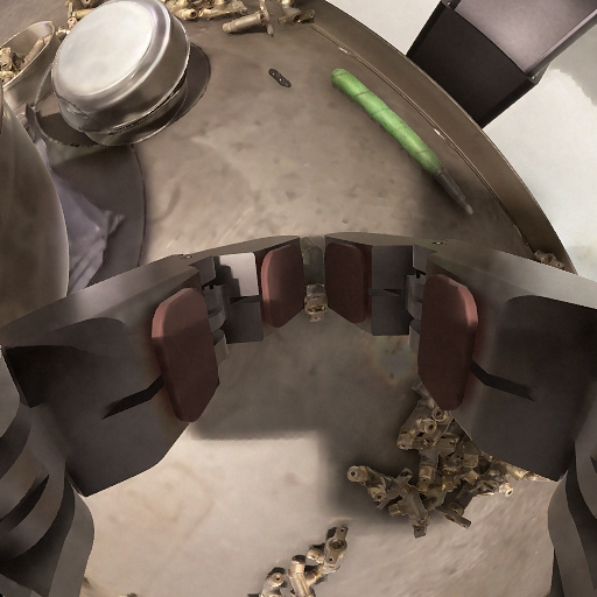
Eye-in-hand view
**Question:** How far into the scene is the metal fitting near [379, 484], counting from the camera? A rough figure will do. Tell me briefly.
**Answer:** That's 0.17 m.

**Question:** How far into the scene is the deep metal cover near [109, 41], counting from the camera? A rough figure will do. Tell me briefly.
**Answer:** That's 0.11 m.

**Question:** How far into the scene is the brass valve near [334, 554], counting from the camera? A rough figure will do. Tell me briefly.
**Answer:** That's 0.15 m.

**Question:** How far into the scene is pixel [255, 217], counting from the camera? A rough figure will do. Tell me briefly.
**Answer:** That's 0.19 m.

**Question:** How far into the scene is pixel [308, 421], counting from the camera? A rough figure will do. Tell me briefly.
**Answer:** That's 0.18 m.

